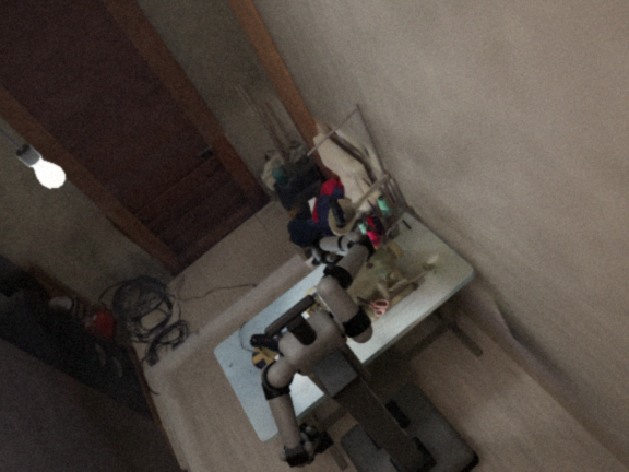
Can you tell how much farther the camera is from the surface at (220, 274) than from the surface at (446, 290)? Measure in feet. Use a full sentence.
The difference in camera distance, the surface at (220, 274) minus the surface at (446, 290), is 5.5 feet.
I'm wondering how far the surface at (146, 21) is from the surface at (220, 274). Measure in feet. Use a full sentence.
The surface at (220, 274) and the surface at (146, 21) sit about 5.6 feet from each other.
Estimate the distance between the camera and the surface at (104, 72). Measure in feet. Use a full sentence.
The distance from the camera to the surface at (104, 72) is 9.9 feet.
Quick one: depth of the surface at (146, 21)? Measure in feet. Use a full sentence.
Seen from the camera, the surface at (146, 21) lies at a depth of 9.8 feet.
Between the surface at (446, 290) and the surface at (398, 375), how far is it? Measure in feet. Use a full sentence.
The surface at (398, 375) and the surface at (446, 290) are 2.6 feet apart.
Which lies at the greater depth: the surface at (559, 412) or the surface at (69, 178)? Use a full sentence.
Measured from the camera, the farther of the surface at (559, 412) and the surface at (69, 178) is the surface at (69, 178).
What's the distance from my viewpoint to the surface at (398, 375)? Measure in feet. Use a full sentence.
The scene depth at the surface at (398, 375) is 9.3 feet.
